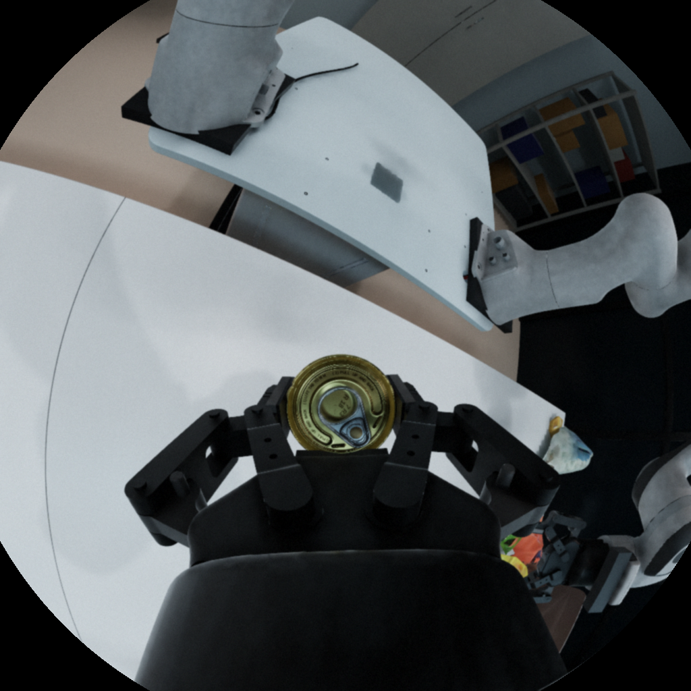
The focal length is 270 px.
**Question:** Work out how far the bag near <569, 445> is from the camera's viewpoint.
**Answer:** 25.4 in

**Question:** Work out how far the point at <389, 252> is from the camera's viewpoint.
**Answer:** 14.6 in

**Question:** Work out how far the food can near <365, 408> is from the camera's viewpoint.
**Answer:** 5.1 in

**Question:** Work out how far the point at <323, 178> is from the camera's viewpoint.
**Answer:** 12.6 in

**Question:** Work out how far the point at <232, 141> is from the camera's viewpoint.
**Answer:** 9.2 in

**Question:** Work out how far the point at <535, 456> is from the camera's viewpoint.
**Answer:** 2.8 in

